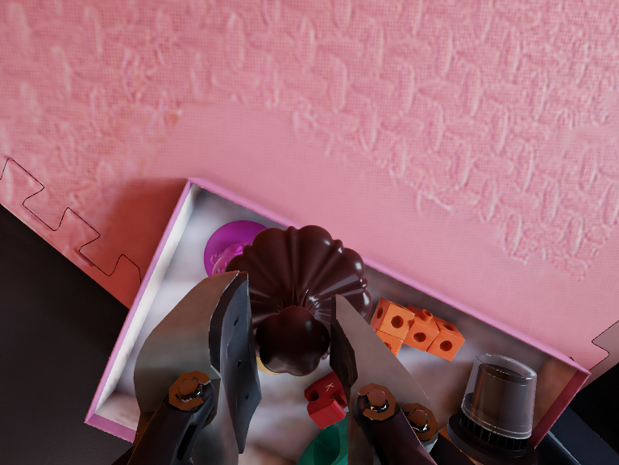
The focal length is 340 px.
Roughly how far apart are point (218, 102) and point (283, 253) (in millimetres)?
133

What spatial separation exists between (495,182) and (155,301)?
25.7cm

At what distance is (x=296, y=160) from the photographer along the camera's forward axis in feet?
0.753

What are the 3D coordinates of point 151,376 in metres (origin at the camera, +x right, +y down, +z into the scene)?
(-0.037, 0.033, 0.078)

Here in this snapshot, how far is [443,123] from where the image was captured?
0.227m

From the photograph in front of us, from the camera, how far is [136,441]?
0.248 ft

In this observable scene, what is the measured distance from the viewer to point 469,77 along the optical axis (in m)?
0.221

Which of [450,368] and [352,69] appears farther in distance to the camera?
[450,368]

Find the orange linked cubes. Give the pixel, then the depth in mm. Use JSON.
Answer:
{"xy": [425, 330], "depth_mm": 232}

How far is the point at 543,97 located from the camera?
22.4 centimetres

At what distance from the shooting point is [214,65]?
0.706 ft

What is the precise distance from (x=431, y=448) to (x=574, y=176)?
0.239m

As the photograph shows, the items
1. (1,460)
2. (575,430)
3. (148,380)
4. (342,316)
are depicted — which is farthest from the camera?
(575,430)

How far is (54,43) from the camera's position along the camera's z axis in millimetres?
210

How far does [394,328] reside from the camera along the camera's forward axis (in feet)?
0.760

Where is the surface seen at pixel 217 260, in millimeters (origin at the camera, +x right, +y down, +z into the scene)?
(-58, 17, 212)

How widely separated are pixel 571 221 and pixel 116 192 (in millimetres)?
320

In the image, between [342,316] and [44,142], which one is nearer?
[342,316]
